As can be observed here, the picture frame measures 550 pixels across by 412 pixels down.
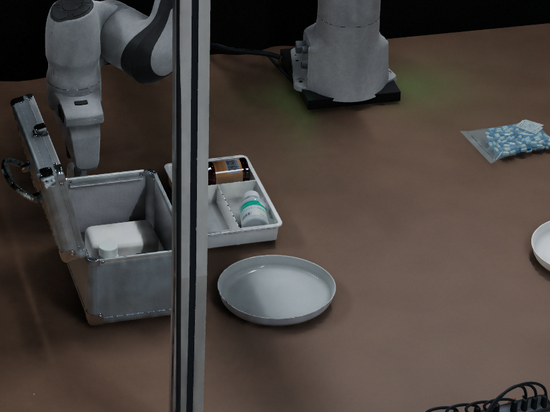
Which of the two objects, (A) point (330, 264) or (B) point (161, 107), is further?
(B) point (161, 107)

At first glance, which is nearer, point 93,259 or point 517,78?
point 93,259

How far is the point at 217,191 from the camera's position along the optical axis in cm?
393.9

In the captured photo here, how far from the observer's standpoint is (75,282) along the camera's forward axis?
146.06 inches

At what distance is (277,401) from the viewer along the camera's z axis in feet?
11.427

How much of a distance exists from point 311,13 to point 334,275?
31.43 inches

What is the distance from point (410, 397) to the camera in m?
3.500

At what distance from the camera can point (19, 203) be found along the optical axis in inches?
155.33

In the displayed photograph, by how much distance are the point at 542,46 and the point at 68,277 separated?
3.844 feet

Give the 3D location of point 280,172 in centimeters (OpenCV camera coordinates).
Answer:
(0.8, -5.7, 405.3)

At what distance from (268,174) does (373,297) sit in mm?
408

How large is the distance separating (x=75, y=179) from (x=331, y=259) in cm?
42.6

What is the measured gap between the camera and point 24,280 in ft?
12.283

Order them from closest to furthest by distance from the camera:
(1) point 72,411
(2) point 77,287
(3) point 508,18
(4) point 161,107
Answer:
(1) point 72,411
(2) point 77,287
(4) point 161,107
(3) point 508,18

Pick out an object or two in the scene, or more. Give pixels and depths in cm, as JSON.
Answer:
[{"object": "silver case", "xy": [126, 291], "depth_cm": 361.5}, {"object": "white medicine bottle", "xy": [257, 209], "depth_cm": 385.5}, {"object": "gray plate", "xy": [244, 288], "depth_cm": 373.2}]

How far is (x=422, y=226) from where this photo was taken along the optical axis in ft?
12.840

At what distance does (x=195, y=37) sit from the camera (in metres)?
3.026

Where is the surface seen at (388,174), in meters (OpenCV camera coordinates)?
(0.191, -0.054, 4.057)
